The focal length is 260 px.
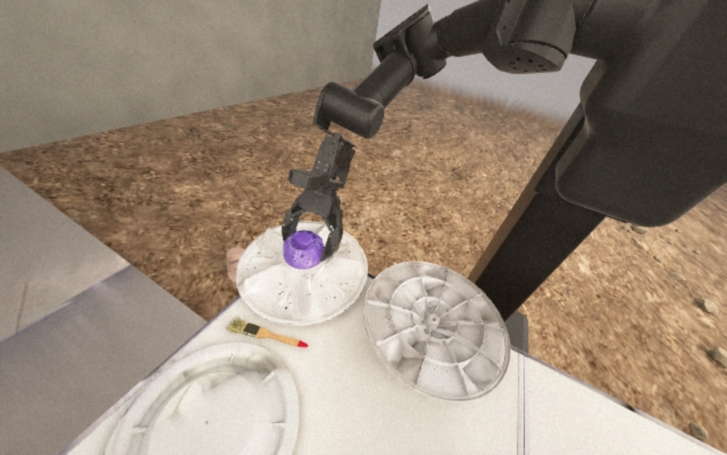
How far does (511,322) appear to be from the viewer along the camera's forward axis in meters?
1.157

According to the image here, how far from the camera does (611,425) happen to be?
48.6 cm

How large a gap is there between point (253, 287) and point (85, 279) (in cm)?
130.5

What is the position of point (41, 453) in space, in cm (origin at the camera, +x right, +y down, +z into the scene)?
(-100.0, 70.1, 80.0)

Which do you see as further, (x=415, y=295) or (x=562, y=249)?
(x=562, y=249)

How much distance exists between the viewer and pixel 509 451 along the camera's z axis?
43.4 cm

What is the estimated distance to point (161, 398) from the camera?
41.3 cm

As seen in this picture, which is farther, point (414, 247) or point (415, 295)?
point (414, 247)

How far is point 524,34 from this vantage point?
35.8 cm

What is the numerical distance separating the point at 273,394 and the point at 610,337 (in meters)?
1.928

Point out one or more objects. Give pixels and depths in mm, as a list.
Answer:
- white pulsator (264,281): 578 mm
- grey washing machine pulsator (442,316): 571 mm
- brush (244,327): 518 mm

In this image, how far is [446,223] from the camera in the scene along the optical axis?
2100 millimetres

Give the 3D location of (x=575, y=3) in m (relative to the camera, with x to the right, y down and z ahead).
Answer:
(0.270, -0.284, 0.328)

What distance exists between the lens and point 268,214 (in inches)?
73.36

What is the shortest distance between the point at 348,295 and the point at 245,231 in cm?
133.5

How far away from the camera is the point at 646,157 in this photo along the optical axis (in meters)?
0.371

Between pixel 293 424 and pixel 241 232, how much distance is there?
4.853 feet

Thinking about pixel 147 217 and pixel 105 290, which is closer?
pixel 105 290
